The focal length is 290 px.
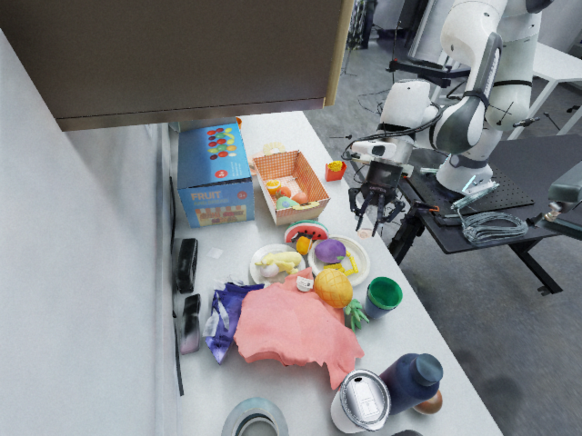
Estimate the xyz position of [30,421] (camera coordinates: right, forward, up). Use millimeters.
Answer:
(-195, 215, -152)

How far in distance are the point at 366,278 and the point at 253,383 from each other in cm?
39.6

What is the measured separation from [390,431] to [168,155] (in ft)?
3.555

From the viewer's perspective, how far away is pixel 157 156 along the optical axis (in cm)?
94.3

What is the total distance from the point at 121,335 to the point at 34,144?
0.270 metres

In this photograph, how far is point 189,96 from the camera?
1.149ft

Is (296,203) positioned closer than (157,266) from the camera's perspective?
No

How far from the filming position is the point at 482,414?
0.605m

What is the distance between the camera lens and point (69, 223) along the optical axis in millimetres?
319

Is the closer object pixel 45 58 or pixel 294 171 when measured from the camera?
pixel 45 58

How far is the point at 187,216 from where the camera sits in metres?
0.842

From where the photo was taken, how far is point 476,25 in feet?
1.992

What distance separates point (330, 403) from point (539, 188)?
4.242 ft

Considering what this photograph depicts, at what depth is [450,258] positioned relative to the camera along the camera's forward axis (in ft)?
6.435

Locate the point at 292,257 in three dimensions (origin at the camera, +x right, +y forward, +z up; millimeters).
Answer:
(4, 777, -107)

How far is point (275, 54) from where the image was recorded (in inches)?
13.49

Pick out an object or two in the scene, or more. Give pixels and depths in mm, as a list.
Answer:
- toy watermelon slice (295, 228): 851 mm
- tumbler (359, 396): 489 mm
- orange pineapple plushie (336, 283): 687 mm
- black pinkish block (189, 347): 635 mm
- purple round plushie (331, 252): 787 mm
- salmon pink cloth (312, 335): 607 mm

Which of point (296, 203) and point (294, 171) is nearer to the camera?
point (296, 203)
